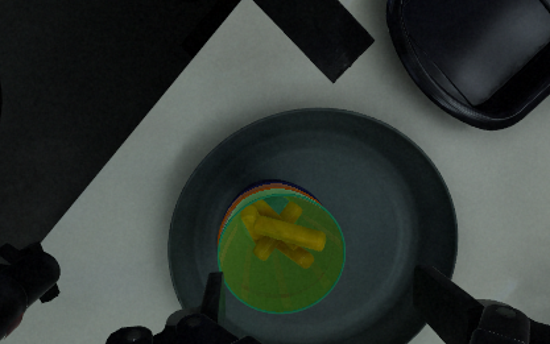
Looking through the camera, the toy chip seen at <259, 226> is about 23.7 centimetres away.
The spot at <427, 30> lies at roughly 31.3 centimetres from the camera.
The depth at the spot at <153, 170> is 30.5 centimetres.
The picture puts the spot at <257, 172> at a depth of 31.1 centimetres.
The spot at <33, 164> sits 101.3 centimetres from the camera.
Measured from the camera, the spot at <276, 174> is 31.3 centimetres away.
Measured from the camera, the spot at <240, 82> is 30.2 centimetres away.
